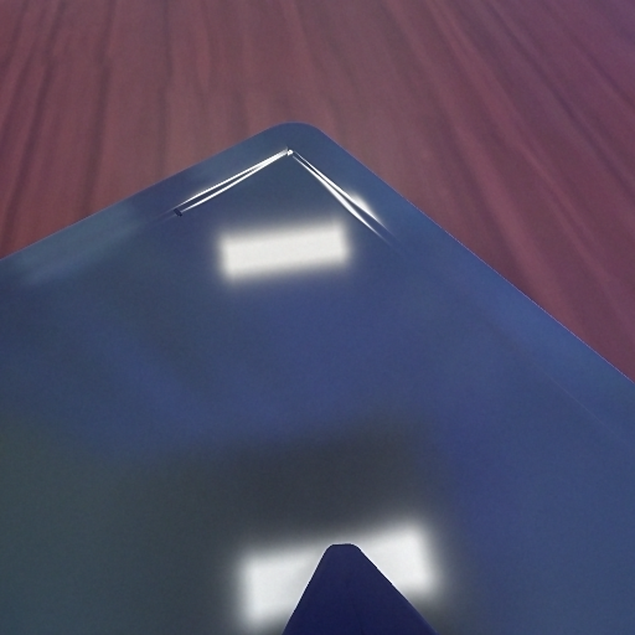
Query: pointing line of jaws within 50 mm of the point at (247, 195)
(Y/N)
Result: N
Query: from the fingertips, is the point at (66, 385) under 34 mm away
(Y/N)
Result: N
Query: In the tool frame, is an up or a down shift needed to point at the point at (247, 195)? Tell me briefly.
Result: Move the gripper up.
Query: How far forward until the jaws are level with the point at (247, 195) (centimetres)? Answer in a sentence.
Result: For the fingertips to be even with the point at (247, 195), the arm must advance 6.2 cm.
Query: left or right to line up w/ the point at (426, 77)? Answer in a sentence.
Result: With respect to the fingers, the point at (426, 77) is located on the right.
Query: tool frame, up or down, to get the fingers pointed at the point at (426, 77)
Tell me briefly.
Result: You'd move up.
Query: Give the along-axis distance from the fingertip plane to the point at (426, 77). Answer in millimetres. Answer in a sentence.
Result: Counting only the direction the gripper points, the point at (426, 77) is ahead of the jaw tips by 167 mm.
